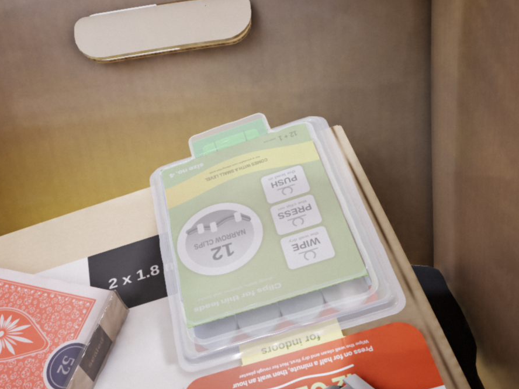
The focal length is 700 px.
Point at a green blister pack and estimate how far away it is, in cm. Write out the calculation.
Location: (286, 250)
Edge pixels: (166, 290), (387, 256)
Apparent size = sqrt((387 - 166)**2 + (290 - 256)**2) = 224 px
Actual size ~ 9.7 cm
Distance = focal length * actual size / apparent size = 700 * 9.7 / 224 = 30.3 cm
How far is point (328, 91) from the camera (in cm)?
42.4
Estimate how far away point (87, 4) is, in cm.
40.7
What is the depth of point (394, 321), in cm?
28.3
